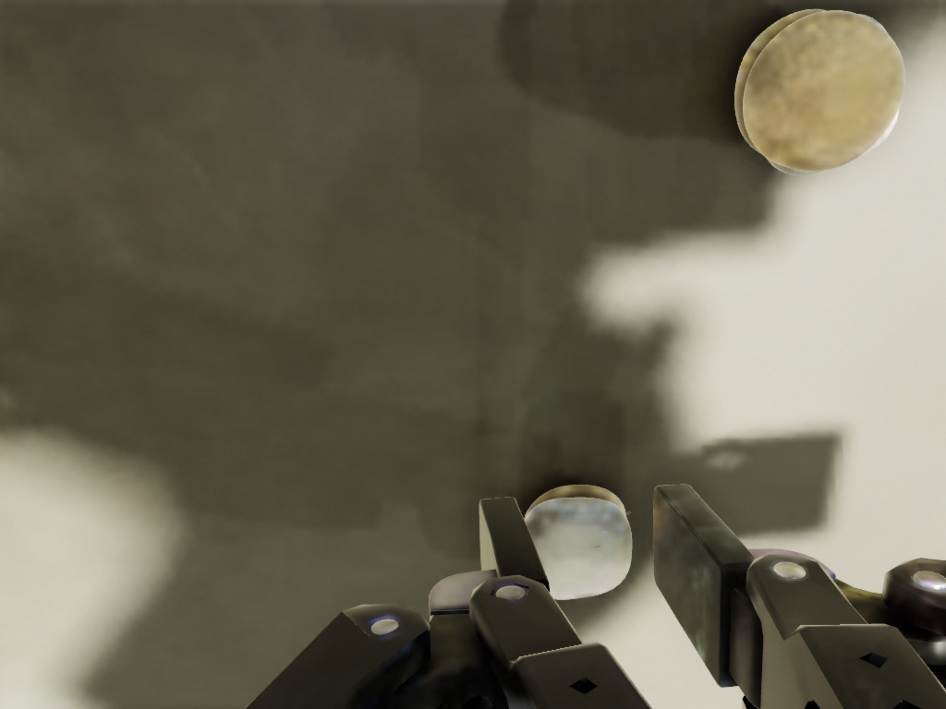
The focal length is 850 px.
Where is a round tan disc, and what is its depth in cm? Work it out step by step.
Location: (805, 103)
Endpoints: (771, 40), (874, 143)
Apparent size = √((874 - 771)² + (143 - 40)²) = 146 px
Real size ≈ 2.3 cm
Depth = focal length · real size / apparent size = 850 · 2.3 / 146 = 13.4 cm
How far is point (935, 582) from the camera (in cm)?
12.1
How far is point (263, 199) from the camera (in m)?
0.15
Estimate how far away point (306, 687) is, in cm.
10.2
